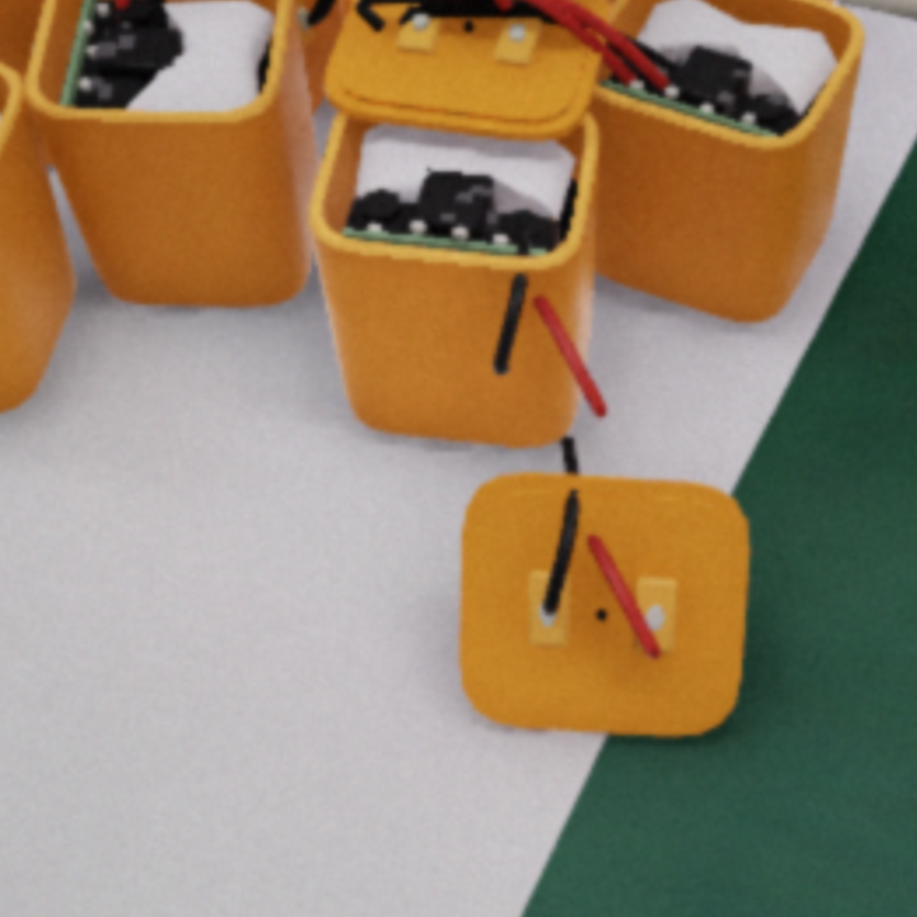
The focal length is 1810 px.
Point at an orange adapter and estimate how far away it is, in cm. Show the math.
Position in the image: (687, 124)
Edges: (347, 17), (839, 181)
Size in the image = √((839 - 347)² + (181 - 17)²) = 519 px
True size ≈ 6.9 cm
Depth = focal length · true size / size in the image = 1810 · 6.9 / 519 = 24.1 cm
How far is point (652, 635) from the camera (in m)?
0.209
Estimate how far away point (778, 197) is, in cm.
23.7
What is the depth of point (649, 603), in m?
0.212
